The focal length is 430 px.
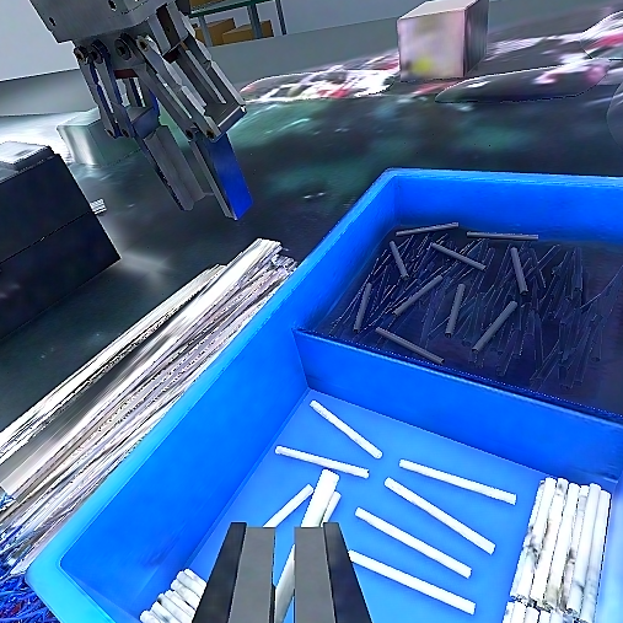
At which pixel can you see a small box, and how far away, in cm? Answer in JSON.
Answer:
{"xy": [433, 44], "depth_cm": 79.7}

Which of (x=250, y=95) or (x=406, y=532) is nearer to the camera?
(x=406, y=532)

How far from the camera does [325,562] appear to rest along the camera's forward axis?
9.7cm

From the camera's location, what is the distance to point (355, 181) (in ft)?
1.91

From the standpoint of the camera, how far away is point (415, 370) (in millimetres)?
242

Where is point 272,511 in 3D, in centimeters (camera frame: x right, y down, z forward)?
(-2.5, 12.0, 25.4)

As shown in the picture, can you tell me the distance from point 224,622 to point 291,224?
0.48 m

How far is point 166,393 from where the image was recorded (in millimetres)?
282

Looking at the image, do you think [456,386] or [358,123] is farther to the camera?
[358,123]

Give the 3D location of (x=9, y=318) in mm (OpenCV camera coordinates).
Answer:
(-343, 9, 468)

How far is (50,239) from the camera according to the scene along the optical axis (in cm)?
47.9

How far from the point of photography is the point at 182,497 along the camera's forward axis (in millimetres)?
224

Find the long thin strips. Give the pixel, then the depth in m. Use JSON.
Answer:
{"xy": [71, 487], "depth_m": 0.240}

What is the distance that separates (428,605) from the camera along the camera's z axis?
0.676ft

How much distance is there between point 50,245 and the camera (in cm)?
48.1

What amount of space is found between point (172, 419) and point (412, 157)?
20.19 inches

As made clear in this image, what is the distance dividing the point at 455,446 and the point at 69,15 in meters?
0.33

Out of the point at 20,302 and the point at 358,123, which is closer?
the point at 20,302

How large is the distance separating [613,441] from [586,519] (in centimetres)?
4.1
